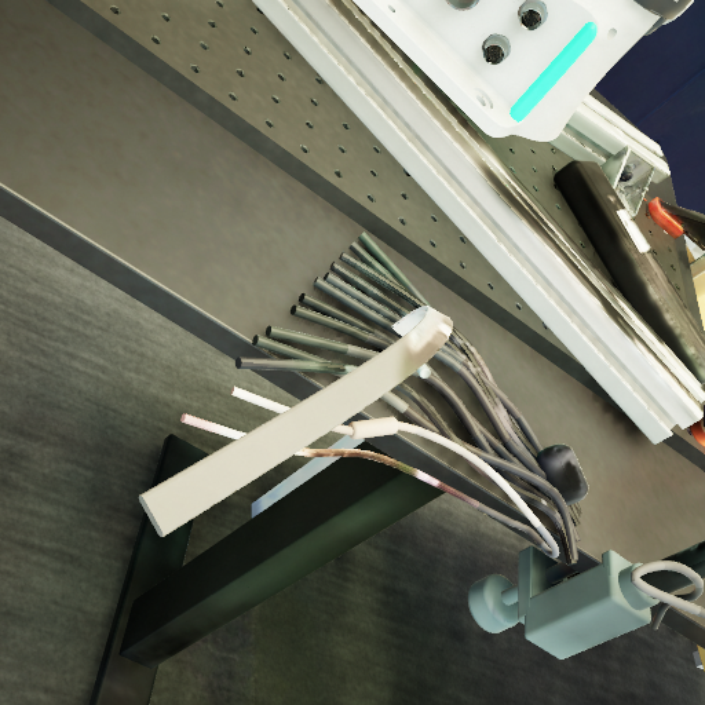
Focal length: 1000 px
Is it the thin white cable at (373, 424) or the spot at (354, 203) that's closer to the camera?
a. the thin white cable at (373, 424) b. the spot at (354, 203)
a

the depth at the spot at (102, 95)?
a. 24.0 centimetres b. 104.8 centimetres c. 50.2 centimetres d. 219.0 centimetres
c

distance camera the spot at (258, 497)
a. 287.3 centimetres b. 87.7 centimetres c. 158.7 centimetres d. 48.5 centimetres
c

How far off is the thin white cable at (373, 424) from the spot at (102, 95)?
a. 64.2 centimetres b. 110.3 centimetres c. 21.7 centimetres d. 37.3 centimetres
c

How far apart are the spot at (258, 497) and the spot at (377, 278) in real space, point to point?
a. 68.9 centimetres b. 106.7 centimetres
b

